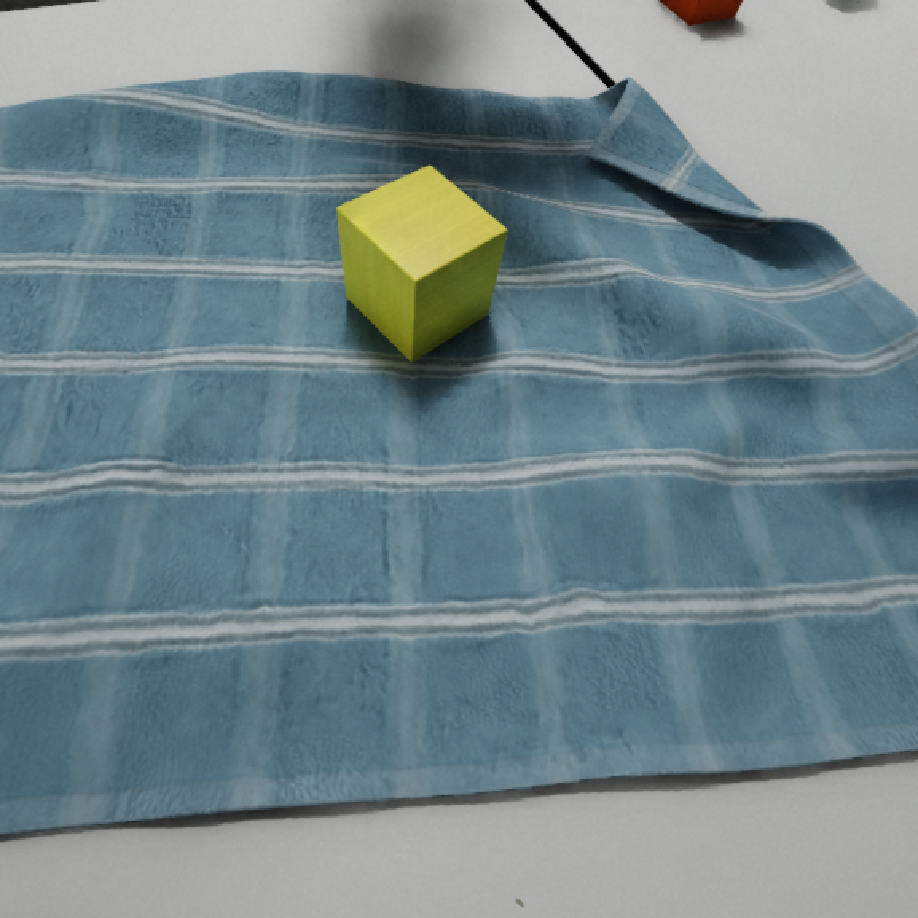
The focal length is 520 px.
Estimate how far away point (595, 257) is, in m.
0.26
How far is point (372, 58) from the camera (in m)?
0.35
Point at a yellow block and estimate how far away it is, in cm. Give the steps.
Position in the image: (407, 225)
Endpoints: (360, 197), (481, 318)
Apparent span = sqrt((481 - 360)^2 + (318 - 197)^2) = 171 px
Physical span ≈ 7.5 cm
Depth = focal length * physical span / apparent span = 520 * 7.5 / 171 = 22.8 cm
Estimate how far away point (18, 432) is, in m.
0.21
